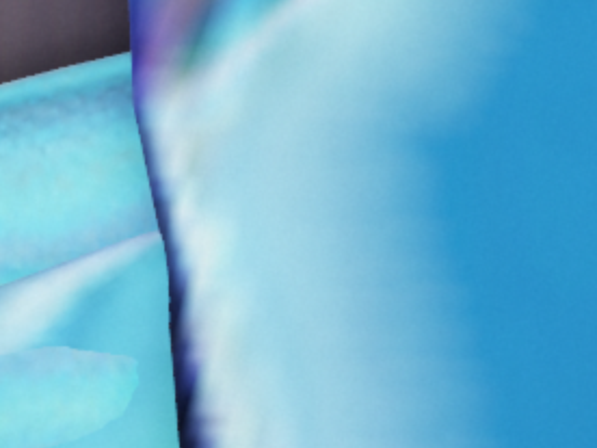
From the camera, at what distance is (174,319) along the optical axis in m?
0.226

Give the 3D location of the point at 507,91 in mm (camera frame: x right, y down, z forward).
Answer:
(24, -15, 228)

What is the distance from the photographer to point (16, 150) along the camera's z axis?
0.227 meters

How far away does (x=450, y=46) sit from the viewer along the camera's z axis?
227 mm

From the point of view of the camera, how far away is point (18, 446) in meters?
0.225

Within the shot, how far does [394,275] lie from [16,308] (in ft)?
0.139

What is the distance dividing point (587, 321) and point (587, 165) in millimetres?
18

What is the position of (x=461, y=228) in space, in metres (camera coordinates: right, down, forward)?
(0.018, 0.000, 0.225)

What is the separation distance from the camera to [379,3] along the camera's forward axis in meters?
0.225

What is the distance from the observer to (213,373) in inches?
8.77

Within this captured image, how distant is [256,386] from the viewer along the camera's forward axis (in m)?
0.222

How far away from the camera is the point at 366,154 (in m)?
0.224

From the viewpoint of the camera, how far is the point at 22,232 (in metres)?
0.227

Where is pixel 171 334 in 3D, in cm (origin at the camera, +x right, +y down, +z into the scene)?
(-1.4, 1.2, 22.7)
